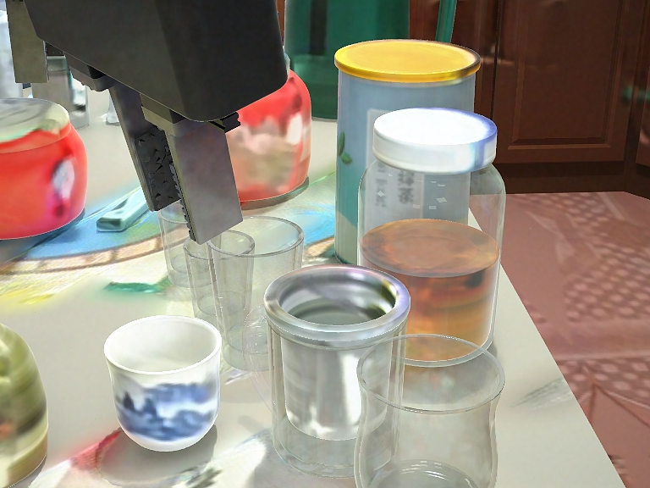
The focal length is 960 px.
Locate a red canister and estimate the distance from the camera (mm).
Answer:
(32,206), 766 mm

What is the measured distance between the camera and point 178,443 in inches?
20.39

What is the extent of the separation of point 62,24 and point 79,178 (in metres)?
0.420

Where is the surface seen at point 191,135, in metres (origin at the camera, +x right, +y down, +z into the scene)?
(-0.054, -0.043, 0.387)

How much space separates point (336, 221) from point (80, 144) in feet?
0.765

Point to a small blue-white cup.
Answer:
(150, 394)

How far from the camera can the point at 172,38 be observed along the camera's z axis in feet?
1.040

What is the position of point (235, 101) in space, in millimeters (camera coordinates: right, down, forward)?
(-31, -50, 335)

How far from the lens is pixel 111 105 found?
105.6cm

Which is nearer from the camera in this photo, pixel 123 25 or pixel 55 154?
pixel 123 25

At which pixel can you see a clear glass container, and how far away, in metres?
(429, 432), 0.427 metres

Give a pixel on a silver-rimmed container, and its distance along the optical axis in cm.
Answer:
(351,317), 53.2 cm

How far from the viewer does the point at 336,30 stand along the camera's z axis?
103.0 cm

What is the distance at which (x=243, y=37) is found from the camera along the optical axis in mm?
326

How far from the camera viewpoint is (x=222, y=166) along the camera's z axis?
0.404m

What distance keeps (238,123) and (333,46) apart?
719mm

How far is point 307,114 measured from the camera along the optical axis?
2.818 ft

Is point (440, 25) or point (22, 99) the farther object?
point (440, 25)

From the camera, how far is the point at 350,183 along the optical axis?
702 millimetres

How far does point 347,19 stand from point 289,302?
58.0 centimetres

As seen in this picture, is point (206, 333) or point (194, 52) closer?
point (194, 52)
